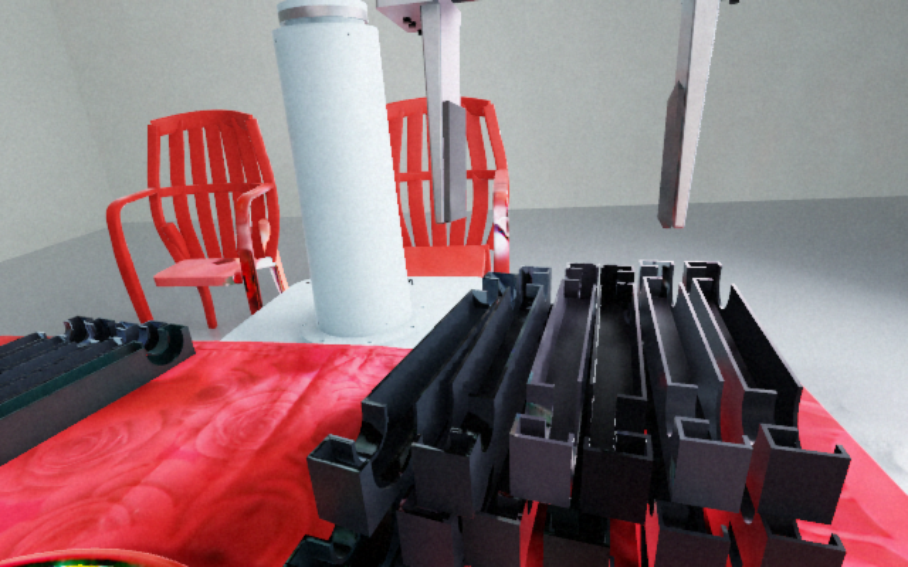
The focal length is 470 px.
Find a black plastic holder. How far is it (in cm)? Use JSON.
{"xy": [67, 397], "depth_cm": 33.1}
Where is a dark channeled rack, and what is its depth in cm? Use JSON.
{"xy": [698, 416], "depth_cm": 21.6}
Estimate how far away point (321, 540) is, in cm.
16.7
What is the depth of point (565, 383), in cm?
24.6
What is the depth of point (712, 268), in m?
0.325
